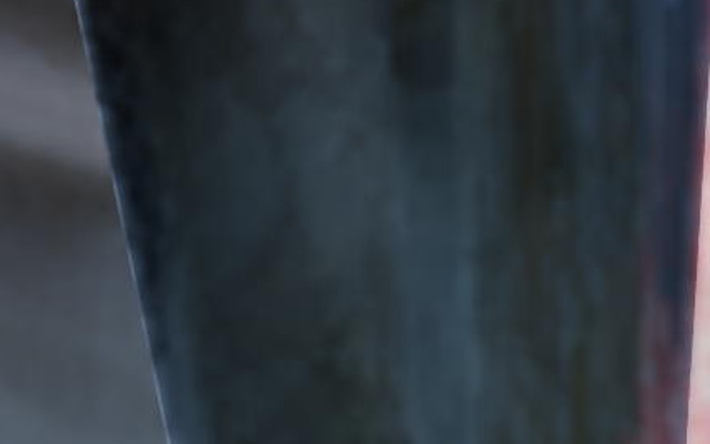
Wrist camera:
Need depth of the point at [680, 379] from the camera. Roughly is fine. Say it as you would aloud. -> Four centimetres.
Need depth of the point at [107, 306] from the camera. Roughly is fine. Say it as you would aloud. -> Twenty-five centimetres.
Need depth of the point at [516, 37] from the camera. Roughly is fine. Say it as you would aloud. -> Three centimetres.
Need depth of the point at [130, 44] from the camera. Roughly is fine. Say it as you would aloud. -> Four centimetres.
Need depth of the point at [564, 98] from the camera. Roughly is fine. Say it as you would aloud. -> Three centimetres.
Need depth of the point at [335, 138] from the camera. Roughly is fine. Say it as you would aloud. -> Four centimetres.
